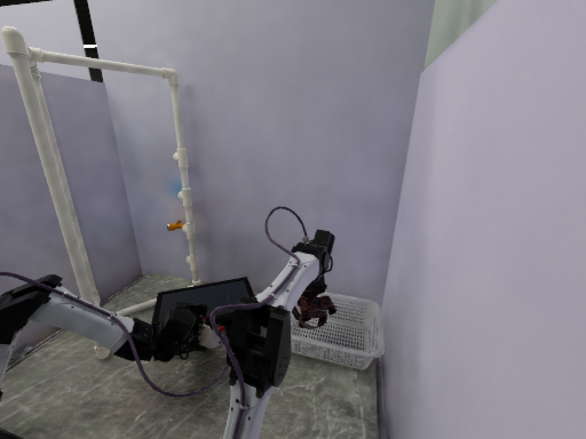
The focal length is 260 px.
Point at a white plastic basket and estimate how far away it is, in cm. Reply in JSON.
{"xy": [371, 314], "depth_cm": 96.5}
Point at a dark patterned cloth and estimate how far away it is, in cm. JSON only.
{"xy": [316, 309], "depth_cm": 78.6}
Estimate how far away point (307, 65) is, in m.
0.834
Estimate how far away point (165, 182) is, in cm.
113.2
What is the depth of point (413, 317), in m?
0.567
